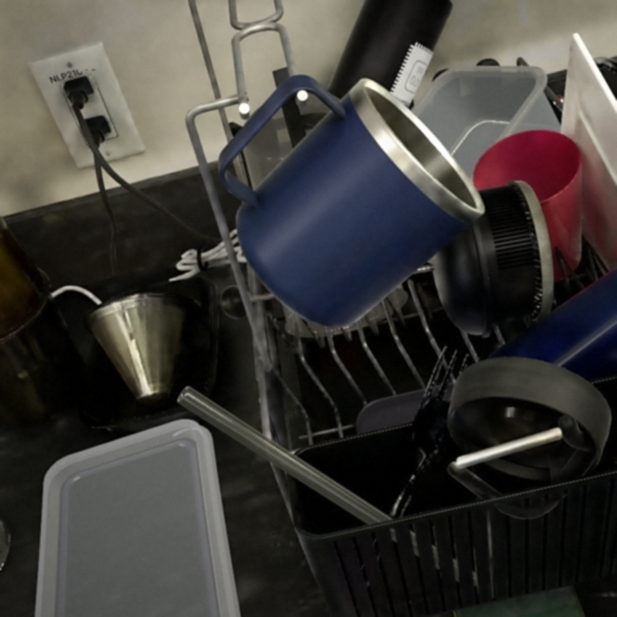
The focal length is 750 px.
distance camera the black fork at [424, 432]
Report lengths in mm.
419 mm
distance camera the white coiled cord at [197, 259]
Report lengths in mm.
819 mm
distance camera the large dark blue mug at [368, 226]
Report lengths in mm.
349 mm
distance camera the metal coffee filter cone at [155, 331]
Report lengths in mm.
671 mm
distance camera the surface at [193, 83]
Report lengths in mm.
755 mm
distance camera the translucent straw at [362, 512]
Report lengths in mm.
422 mm
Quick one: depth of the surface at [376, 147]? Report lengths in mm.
337 mm
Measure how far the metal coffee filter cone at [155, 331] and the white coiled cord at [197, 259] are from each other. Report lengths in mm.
167 mm
